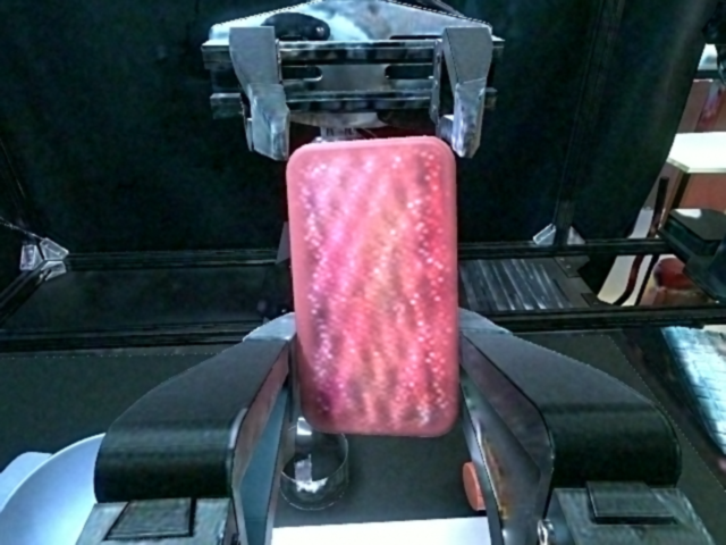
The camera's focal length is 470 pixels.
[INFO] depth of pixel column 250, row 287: 64 centimeters
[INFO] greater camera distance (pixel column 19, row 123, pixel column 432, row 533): pixel column 19, row 123
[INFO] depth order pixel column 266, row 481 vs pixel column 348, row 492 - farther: pixel column 348, row 492
